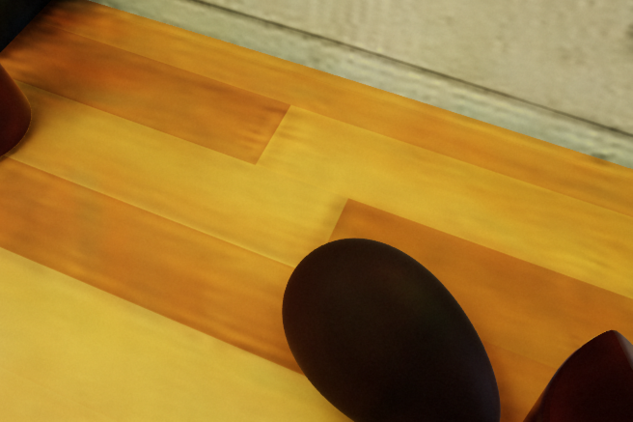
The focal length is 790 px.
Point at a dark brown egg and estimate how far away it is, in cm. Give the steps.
Pixel: (360, 308)
Edges: (283, 329), (475, 329)
Size in pixels = 475 - 283 = 192 px
Actual size: about 4.4 cm
Depth = focal length * actual size / size in pixels = 790 * 4.4 / 192 = 18.1 cm
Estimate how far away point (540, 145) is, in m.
0.261
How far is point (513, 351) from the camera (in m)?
0.212
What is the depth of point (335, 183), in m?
0.248
